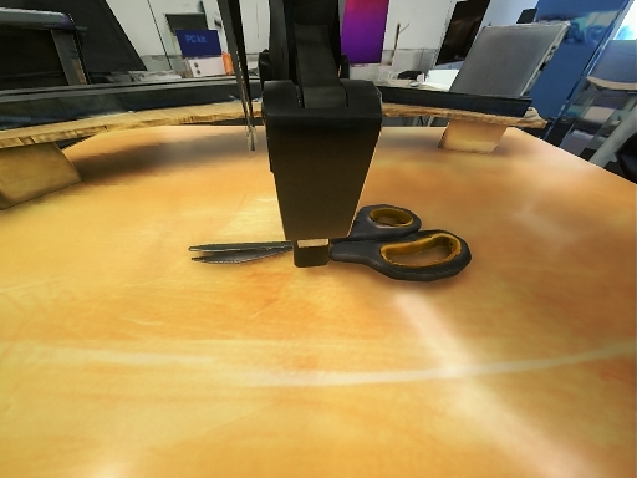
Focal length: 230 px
Estimate depth: the point at x=120, y=203. 21.8 centimetres
Not the pixel distance, the real one: how far is the black handled scissors near x=358, y=249 from the point at x=490, y=253? 10.3 centimetres
Which has the lower depth value, the point at x=392, y=228 or the black curved track near x=185, y=96? the point at x=392, y=228
Given the point at x=436, y=157 and the point at x=24, y=337, return the one closer to the camera. the point at x=24, y=337
Please tell me the depth of the black handled scissors near x=358, y=249 as seen from the camera. 15.9 centimetres
